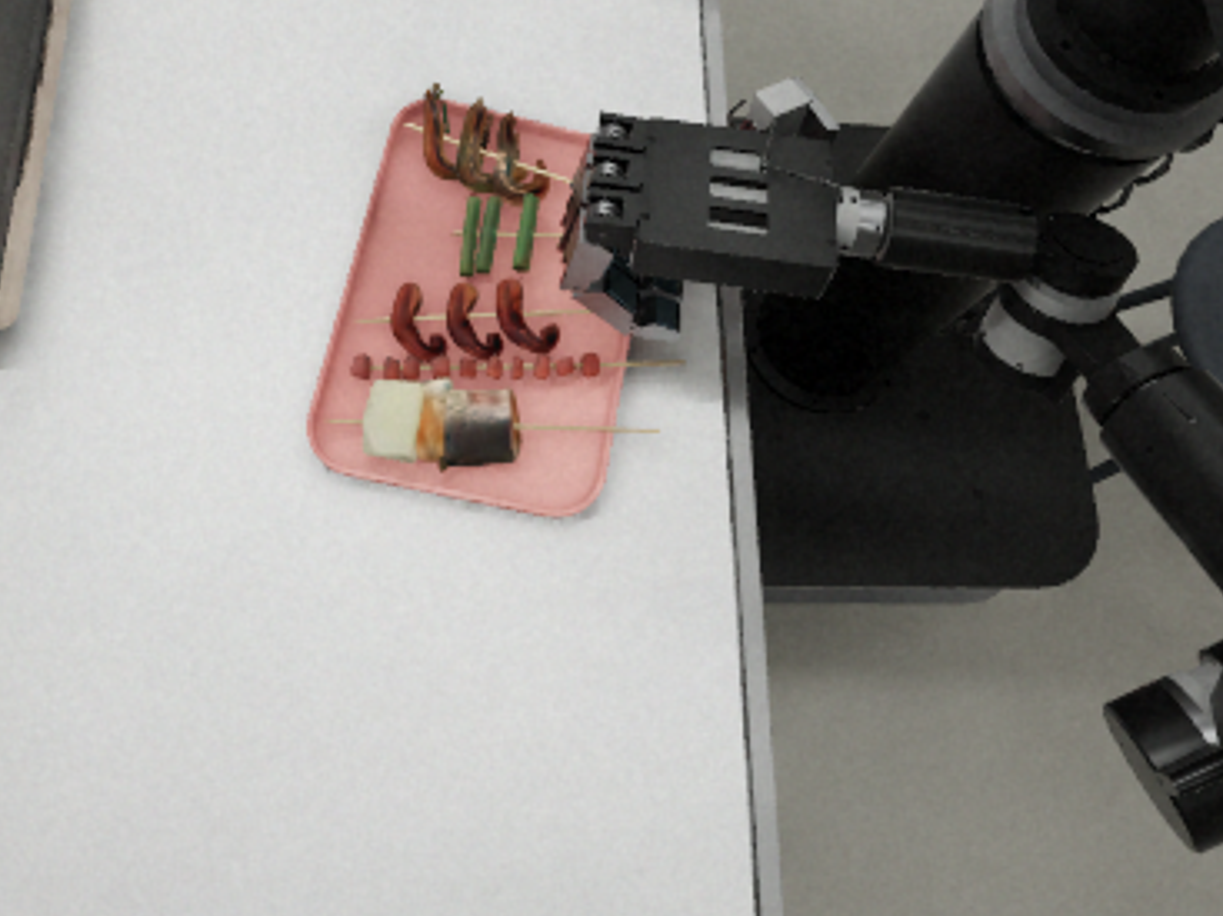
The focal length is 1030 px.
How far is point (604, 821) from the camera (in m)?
0.656
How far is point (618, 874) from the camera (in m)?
0.646
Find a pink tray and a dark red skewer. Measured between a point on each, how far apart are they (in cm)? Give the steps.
Pink tray: pixel (564, 481), depth ≈ 72.8 cm
Dark red skewer: pixel (458, 318), depth ≈ 74.4 cm
Difference across the image ≈ 14.0 cm
Depth difference = 74.4 − 72.8 = 1.6 cm
Distance = √(difference across the image² + depth difference²) = √(14.0² + 1.6²) = 14.1 cm
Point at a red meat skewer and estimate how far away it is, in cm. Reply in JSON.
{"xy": [438, 364], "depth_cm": 73.5}
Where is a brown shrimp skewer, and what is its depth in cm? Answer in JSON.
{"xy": [504, 174], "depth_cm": 78.8}
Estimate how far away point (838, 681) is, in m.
1.425
